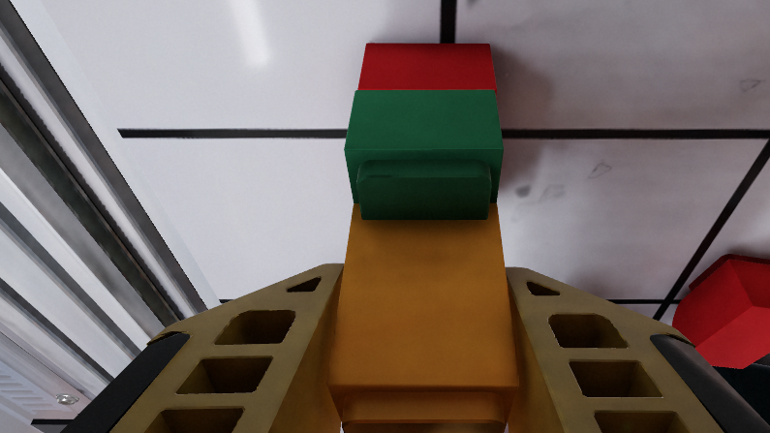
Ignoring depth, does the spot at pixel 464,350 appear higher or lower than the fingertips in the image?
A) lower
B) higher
A
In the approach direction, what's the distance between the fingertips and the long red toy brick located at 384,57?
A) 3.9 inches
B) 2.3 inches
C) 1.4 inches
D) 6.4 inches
C
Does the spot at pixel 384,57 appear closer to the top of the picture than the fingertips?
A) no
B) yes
B
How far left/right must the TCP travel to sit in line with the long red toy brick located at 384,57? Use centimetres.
Left by 1.0 centimetres.
